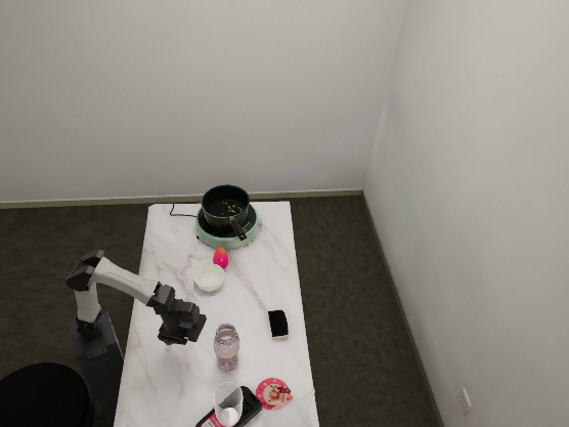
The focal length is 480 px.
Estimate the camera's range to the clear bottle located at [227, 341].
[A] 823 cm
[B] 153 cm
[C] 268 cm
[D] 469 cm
[B]

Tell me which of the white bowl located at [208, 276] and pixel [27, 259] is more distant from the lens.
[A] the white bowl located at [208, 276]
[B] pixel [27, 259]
[B]

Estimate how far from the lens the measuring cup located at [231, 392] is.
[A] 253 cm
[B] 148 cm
[B]

